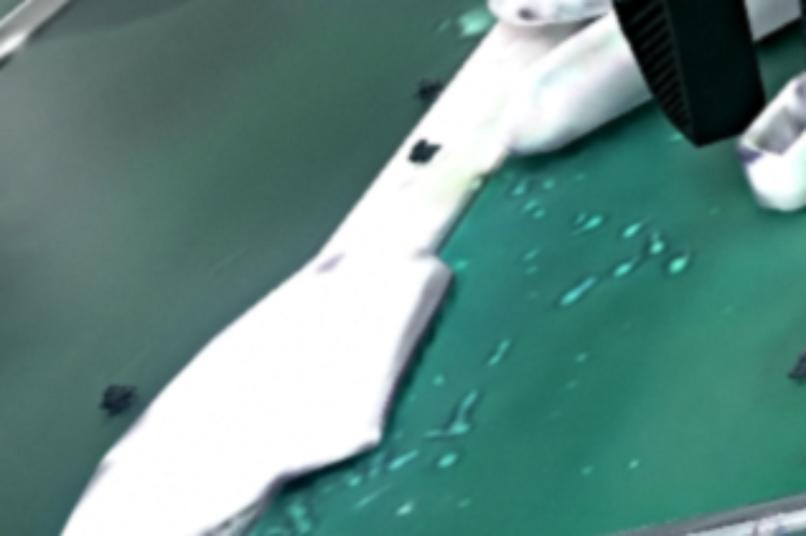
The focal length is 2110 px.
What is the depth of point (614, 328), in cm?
54.4
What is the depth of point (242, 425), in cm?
57.0
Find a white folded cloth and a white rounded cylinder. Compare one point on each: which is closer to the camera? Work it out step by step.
White folded cloth: pixel (258, 422), depth ≈ 56.8 cm
White rounded cylinder: pixel (591, 57), depth ≈ 66.5 cm
Comparison: 56.8 < 66.5
Answer: white folded cloth
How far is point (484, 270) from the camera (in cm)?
61.5
